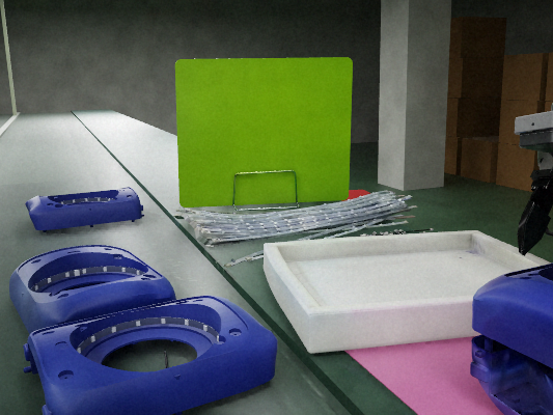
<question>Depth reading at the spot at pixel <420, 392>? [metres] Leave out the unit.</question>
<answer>0.522</answer>
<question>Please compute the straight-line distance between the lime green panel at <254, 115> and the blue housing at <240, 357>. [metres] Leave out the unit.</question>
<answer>0.817</answer>
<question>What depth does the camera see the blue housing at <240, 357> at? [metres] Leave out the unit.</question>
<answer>0.545</answer>
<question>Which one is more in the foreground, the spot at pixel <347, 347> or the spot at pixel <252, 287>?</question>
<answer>spot at pixel <347, 347></answer>
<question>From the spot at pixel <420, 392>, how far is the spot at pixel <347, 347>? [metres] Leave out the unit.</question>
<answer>0.101</answer>
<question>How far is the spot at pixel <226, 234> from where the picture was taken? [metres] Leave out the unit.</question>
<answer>1.018</answer>
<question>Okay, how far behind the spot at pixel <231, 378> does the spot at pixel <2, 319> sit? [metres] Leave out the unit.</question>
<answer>0.214</answer>
